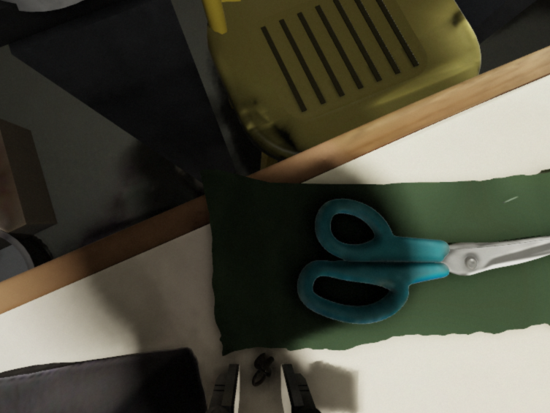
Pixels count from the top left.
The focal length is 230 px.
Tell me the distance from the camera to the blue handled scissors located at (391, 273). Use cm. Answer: 17 centimetres
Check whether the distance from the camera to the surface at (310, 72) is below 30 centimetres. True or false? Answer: false
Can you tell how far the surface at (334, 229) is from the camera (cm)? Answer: 18 centimetres
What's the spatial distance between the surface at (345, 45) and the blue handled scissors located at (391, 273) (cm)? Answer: 54 centimetres
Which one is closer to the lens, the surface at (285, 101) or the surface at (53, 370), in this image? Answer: the surface at (53, 370)
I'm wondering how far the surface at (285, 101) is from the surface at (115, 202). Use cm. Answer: 79 centimetres
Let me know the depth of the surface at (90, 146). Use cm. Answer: 86 centimetres
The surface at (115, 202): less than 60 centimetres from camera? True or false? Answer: false
